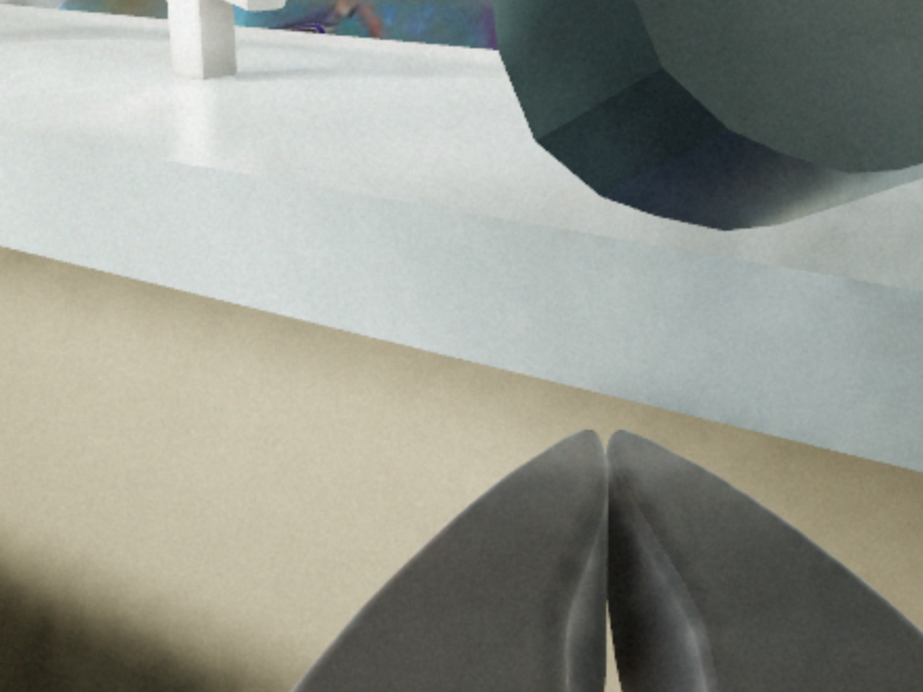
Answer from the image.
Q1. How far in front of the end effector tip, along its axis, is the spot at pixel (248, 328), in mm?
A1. 201 millimetres

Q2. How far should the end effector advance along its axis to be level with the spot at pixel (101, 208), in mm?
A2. 49 millimetres

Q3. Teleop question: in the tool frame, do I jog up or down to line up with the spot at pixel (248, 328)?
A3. down

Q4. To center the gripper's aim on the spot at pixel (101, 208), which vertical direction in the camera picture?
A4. up

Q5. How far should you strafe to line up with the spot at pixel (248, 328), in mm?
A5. left: 85 millimetres

